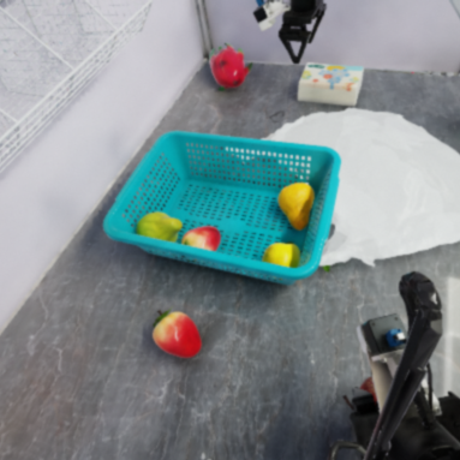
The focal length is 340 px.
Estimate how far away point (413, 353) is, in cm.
18.7
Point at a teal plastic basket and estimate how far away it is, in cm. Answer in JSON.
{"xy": [173, 153], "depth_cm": 68.9}
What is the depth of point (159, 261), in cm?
62.4
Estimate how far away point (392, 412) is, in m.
0.186
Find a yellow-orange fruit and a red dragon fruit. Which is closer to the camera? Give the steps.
Yellow-orange fruit: at (299, 201), depth ~ 59.3 cm
Red dragon fruit: at (233, 65), depth ~ 86.6 cm
Comparison: 59.3 < 86.6
Answer: yellow-orange fruit
